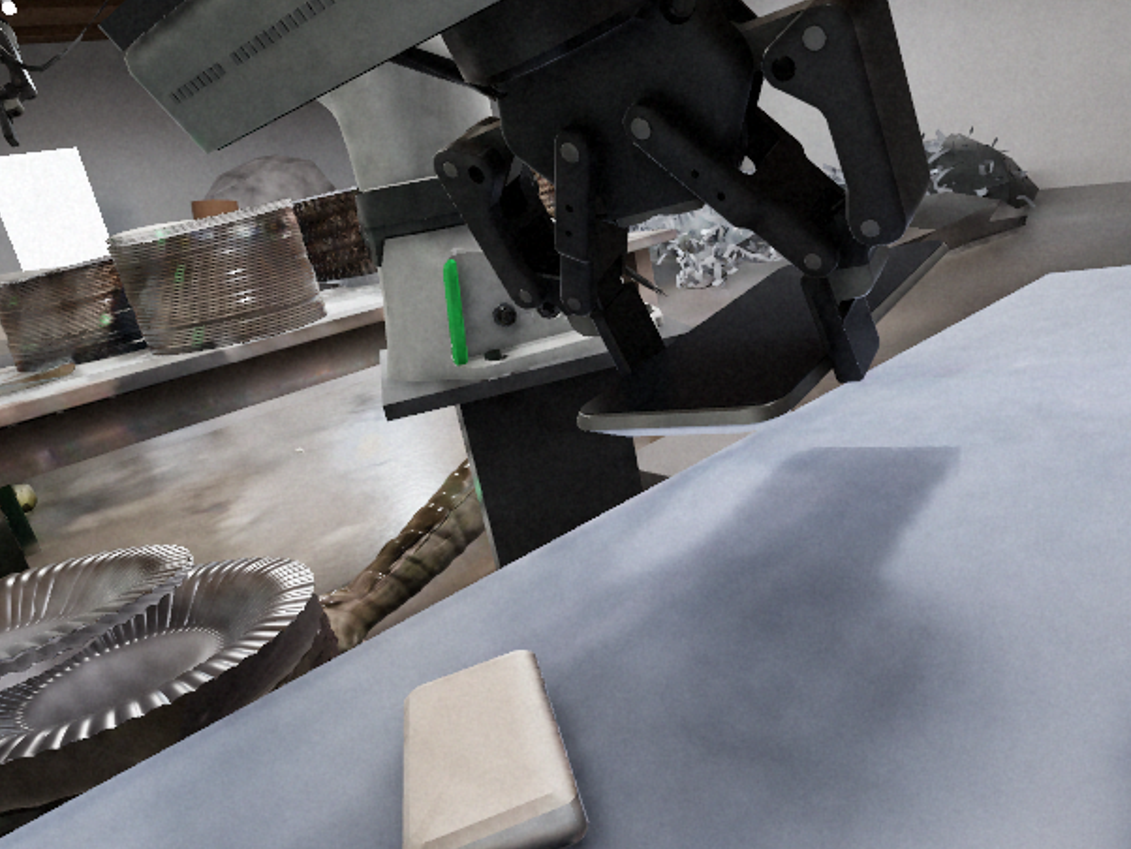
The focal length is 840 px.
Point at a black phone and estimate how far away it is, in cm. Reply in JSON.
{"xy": [733, 367], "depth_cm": 26.2}
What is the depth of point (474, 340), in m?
0.620
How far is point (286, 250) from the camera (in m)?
1.107
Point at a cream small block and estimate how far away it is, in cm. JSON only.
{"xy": [468, 797], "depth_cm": 20.2}
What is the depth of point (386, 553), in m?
1.032
